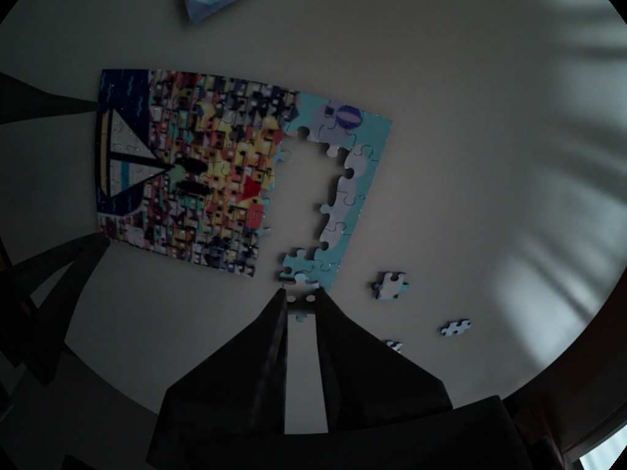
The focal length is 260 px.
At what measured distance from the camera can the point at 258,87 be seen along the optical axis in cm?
9.6

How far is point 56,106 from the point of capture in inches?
1.91

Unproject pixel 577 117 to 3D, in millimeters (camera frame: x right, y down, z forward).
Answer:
(182, -81, 99)

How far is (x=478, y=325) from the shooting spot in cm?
18.0

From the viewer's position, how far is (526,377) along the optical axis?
0.27 meters

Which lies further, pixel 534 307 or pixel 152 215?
pixel 534 307

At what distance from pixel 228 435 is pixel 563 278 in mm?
291

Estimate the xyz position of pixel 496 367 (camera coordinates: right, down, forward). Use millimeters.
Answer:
(216, 157, 226)

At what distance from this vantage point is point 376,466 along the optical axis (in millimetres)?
30

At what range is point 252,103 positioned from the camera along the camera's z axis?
9.9 cm

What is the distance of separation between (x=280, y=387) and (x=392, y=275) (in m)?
0.09

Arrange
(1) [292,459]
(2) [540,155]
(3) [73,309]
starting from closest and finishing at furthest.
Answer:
(1) [292,459]
(3) [73,309]
(2) [540,155]

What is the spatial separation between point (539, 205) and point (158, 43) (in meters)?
0.24

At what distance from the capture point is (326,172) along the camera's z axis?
11.8 cm

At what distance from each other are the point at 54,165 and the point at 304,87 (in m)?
0.16

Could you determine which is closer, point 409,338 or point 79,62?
point 79,62

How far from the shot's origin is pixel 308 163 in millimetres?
116
